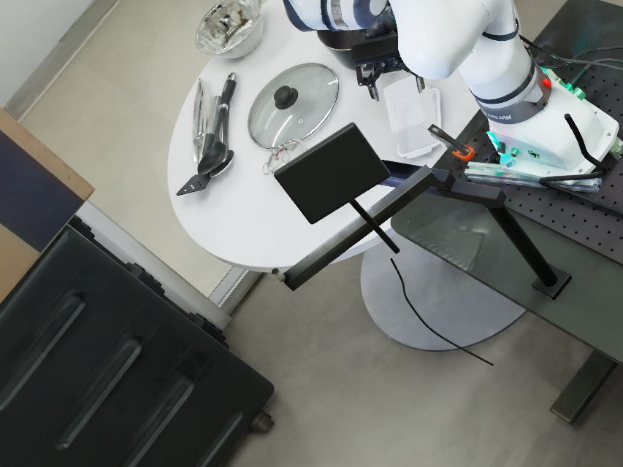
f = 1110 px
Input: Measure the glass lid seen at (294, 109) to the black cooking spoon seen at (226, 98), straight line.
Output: about 0.24 metres
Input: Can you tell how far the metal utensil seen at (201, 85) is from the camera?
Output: about 2.80 metres
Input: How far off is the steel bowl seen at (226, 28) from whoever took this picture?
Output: about 2.86 metres
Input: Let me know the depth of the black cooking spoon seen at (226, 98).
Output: about 2.69 metres
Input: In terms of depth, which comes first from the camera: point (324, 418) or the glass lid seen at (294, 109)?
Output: the glass lid seen at (294, 109)
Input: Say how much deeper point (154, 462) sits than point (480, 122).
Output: about 0.73 metres
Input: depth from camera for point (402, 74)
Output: about 2.45 metres
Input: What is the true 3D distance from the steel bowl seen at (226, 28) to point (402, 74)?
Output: about 0.61 metres
